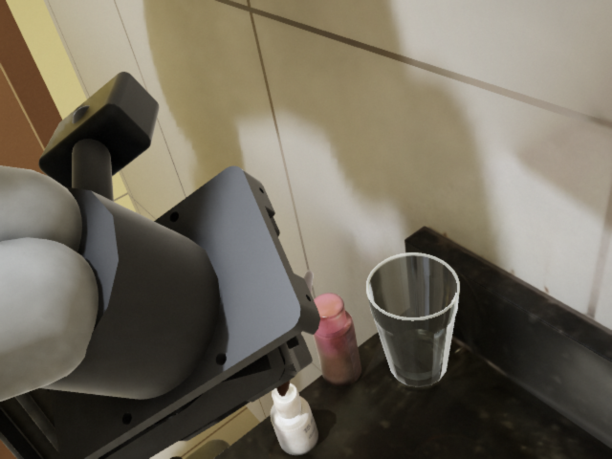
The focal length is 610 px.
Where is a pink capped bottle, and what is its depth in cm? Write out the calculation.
Pixel: (333, 352)
Edges: (318, 355), (357, 345)
Span in the image = √((357 − 318)² + (355 − 345)²) = 40 px
Real span ≈ 3.1 cm
Depth = focal length × real span / span in the image = 610 × 3.1 / 40 = 47.3 cm
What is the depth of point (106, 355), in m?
0.161
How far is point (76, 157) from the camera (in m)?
0.224
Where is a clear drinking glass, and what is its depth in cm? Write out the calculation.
Pixel: (398, 282)
Edges: (413, 252), (413, 386)
Span in the image = 386 − 252 = 134 px
Real span ≈ 10.5 cm
Depth = focal length × real span / span in the image = 610 × 10.5 / 134 = 47.8 cm
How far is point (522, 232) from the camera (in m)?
0.412
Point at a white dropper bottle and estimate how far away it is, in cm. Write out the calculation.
Pixel: (306, 434)
Edges: (275, 433), (314, 419)
Span in the image = √((314 − 275)² + (433 − 419)²) = 41 px
Real span ≈ 3.0 cm
Depth = focal length × real span / span in the image = 610 × 3.0 / 41 = 44.6 cm
